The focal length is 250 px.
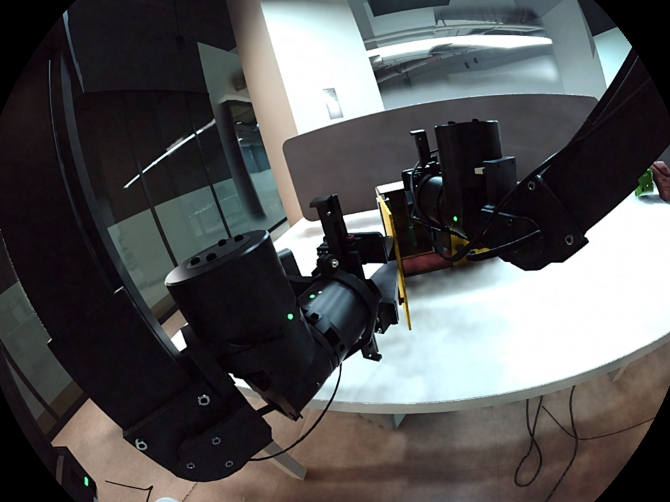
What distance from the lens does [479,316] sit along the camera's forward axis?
0.952 ft

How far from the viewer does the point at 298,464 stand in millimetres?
660

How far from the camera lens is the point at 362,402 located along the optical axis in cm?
23.0

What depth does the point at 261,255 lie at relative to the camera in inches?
4.26

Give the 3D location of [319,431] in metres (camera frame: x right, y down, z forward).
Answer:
(-0.066, 0.771, 0.866)

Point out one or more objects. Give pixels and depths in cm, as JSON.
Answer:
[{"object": "yellow door", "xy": [394, 253], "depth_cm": 27.5}]

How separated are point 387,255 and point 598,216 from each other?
0.169 m

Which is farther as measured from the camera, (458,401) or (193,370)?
(458,401)

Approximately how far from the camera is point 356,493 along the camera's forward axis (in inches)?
22.57

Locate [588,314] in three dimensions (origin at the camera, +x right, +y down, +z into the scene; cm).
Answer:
(33.7, 8.4, 19.9)

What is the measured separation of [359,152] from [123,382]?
0.819 metres

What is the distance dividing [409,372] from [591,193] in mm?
246

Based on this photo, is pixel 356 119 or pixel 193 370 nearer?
pixel 193 370

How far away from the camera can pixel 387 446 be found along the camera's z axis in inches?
28.73

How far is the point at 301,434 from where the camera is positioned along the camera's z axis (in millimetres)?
867

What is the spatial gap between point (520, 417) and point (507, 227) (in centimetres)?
99.6

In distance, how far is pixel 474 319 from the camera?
0.289m
